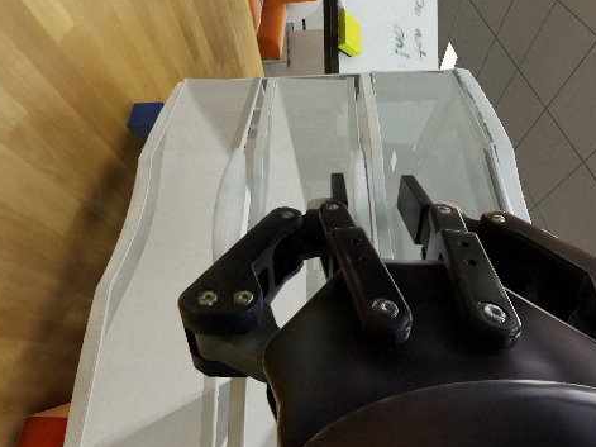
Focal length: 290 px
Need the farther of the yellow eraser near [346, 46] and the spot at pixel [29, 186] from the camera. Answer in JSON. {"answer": "yellow eraser near [346, 46]"}
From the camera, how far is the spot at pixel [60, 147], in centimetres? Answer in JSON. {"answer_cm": 20.2}
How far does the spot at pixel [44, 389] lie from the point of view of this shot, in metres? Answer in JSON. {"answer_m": 0.216}
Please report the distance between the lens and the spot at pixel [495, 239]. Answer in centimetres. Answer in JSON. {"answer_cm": 11.3}
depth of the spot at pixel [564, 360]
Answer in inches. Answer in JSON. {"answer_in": 2.7}
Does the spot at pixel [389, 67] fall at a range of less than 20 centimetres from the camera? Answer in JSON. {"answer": false}
